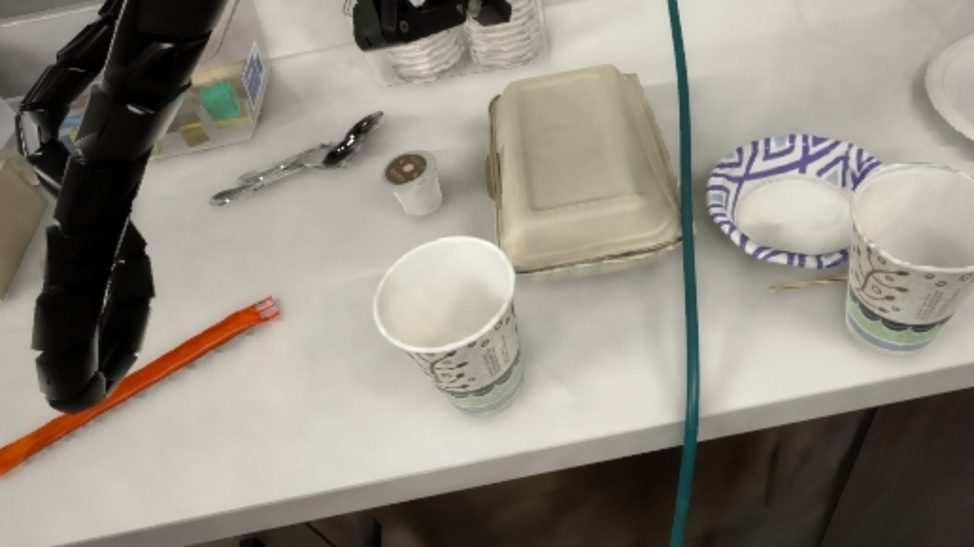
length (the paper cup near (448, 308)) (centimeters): 12.0
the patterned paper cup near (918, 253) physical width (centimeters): 12.5
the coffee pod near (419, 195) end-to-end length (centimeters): 6.0
